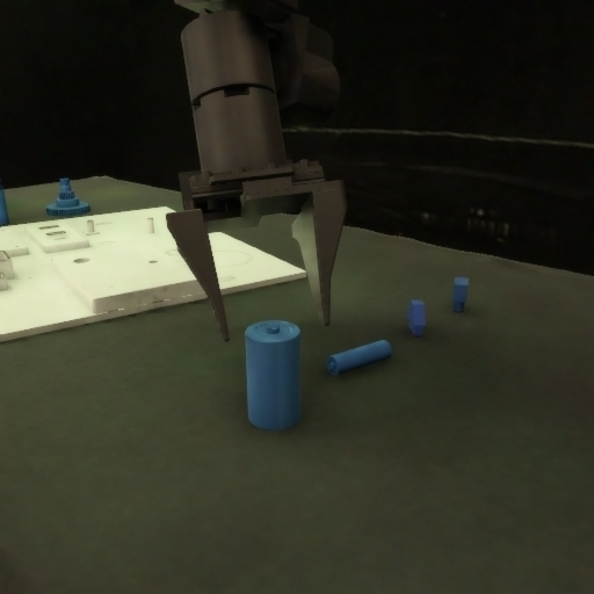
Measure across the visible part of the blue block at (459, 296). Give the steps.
Real size ~ 3.2 cm
Edge pixels: (458, 313), (461, 277)
Size in the image = sqrt((461 - 458)**2 + (313 - 277)**2) = 36 px
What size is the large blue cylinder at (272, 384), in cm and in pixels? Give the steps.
Real size ~ 6.6 cm
Edge pixels: (272, 320), (272, 430)
Size in the image = 430 - 320 = 110 px
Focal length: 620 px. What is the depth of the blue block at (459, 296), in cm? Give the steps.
Depth = focal length * real size / size in the image = 620 * 3.2 / 36 = 55.1 cm
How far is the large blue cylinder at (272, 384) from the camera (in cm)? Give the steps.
Depth = focal length * real size / size in the image = 620 * 6.6 / 110 = 37.2 cm
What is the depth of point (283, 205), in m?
0.395
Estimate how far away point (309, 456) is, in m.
0.343
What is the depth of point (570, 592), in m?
0.254
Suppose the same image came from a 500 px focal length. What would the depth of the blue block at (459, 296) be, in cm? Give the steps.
Depth = focal length * real size / size in the image = 500 * 3.2 / 36 = 44.4 cm
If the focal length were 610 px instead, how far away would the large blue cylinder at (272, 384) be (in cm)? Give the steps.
Depth = focal length * real size / size in the image = 610 * 6.6 / 110 = 36.6 cm
